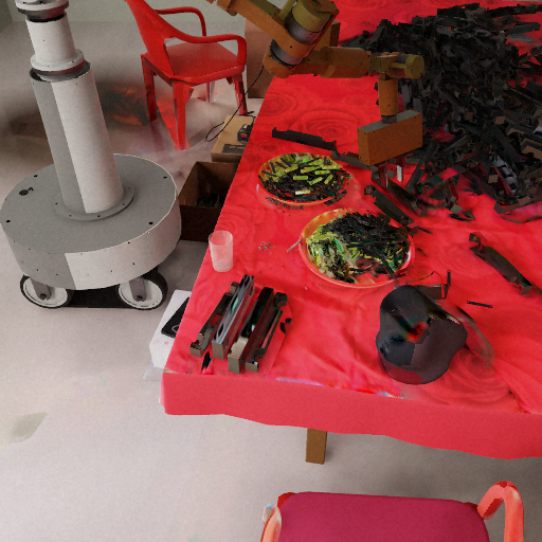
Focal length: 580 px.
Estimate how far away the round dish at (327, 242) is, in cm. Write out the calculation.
Actual size ~ 26.7 cm
Opposite edges: (298, 248), (414, 248)
Apparent size = 414 - 298 = 116 px
Distance = focal length * actual size / apparent size = 580 * 26.7 / 116 = 133.5 cm
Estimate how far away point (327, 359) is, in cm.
113.0
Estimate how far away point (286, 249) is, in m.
1.376
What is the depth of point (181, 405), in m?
1.158
